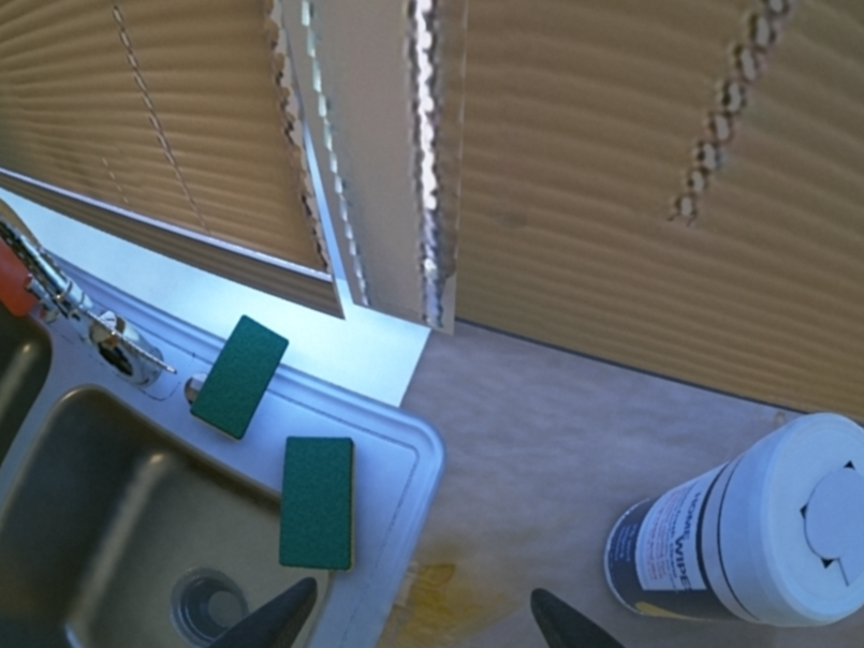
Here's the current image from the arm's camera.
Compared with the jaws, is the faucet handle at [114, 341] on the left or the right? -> Left.
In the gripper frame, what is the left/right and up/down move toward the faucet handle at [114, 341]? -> Left: 27.9 cm, up: 9.1 cm.
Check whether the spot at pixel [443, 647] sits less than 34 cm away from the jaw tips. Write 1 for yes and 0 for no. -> 1
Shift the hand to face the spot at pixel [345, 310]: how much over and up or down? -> Left: 8.5 cm, up: 13.1 cm.
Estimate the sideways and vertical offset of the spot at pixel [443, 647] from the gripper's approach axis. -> Right: 1.0 cm, down: 13.4 cm.
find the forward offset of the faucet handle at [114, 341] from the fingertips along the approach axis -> 16.7 cm.
